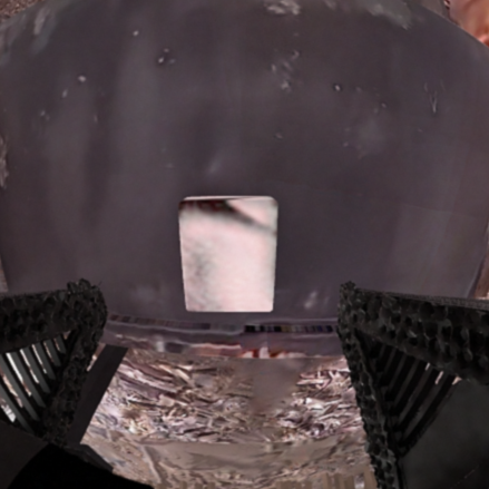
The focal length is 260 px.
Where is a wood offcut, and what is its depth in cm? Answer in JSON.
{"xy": [235, 281], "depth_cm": 14.8}
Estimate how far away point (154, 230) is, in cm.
16.5
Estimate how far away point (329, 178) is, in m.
0.152
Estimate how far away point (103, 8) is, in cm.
10.8
